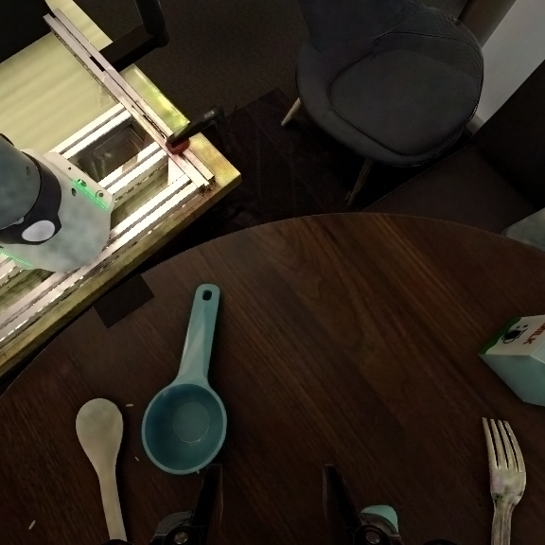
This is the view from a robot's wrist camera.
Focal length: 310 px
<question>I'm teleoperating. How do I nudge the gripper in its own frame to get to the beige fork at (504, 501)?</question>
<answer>7.0 in right, 2.9 in down and 3.5 in forward in the hand's frame.</answer>
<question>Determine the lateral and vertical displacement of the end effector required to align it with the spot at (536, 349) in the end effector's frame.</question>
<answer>Approximately 7.4 in right and 1.7 in up.</answer>
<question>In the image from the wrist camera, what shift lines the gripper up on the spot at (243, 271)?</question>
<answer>Approximately 0.9 in left and 4.0 in up.</answer>
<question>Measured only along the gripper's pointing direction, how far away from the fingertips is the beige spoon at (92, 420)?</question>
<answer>That'd be 4.3 in.</answer>
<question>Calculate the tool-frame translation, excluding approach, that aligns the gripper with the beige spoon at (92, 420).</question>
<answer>Aligning the claw with the beige spoon at (92, 420) in the gripper's own frame takes 5.7 in left and 0.9 in down.</answer>
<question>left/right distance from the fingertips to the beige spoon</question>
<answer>I'd say 5.7 in left.</answer>
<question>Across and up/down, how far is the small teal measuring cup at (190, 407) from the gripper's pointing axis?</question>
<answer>To center the small teal measuring cup at (190, 407) on the tool axis, the gripper moves 2.5 in left and 0.5 in down.</answer>
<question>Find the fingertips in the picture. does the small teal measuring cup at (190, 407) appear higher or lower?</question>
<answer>The small teal measuring cup at (190, 407) is higher in the picture.</answer>
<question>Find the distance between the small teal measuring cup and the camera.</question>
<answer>Looks like 10.0 in.</answer>
